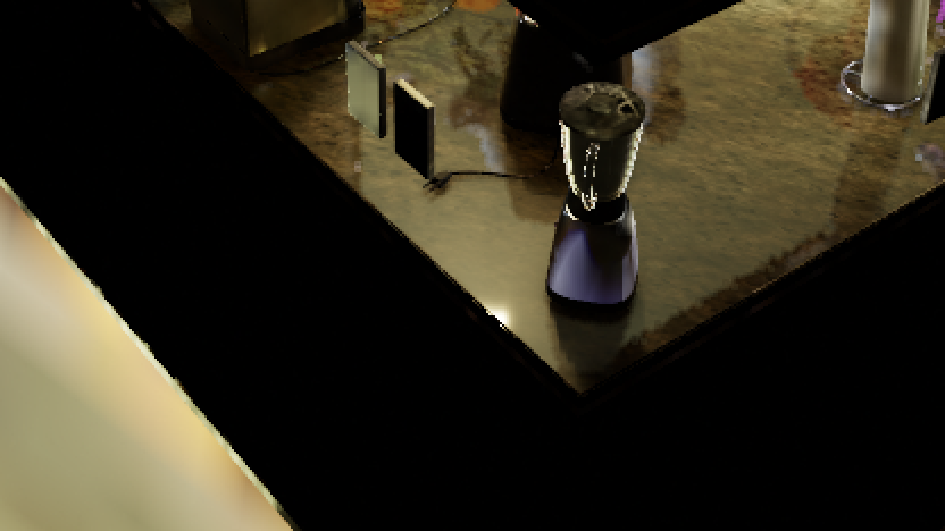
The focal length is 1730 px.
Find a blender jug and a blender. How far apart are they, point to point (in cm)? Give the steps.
Blender jug: pixel (612, 130), depth ≈ 207.7 cm
Blender: pixel (580, 264), depth ≈ 219.4 cm
Difference in the image plane ≈ 17.9 cm
Depth difference = 219.4 − 207.7 = 11.7 cm
Total distance = √(difference in the image plane² + depth difference²) = √(17.9² + 11.7²) = 21.4 cm
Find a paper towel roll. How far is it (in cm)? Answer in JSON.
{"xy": [896, 12], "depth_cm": 252.2}
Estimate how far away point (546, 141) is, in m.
2.519
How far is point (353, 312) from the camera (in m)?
2.573
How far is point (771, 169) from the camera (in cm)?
247.5
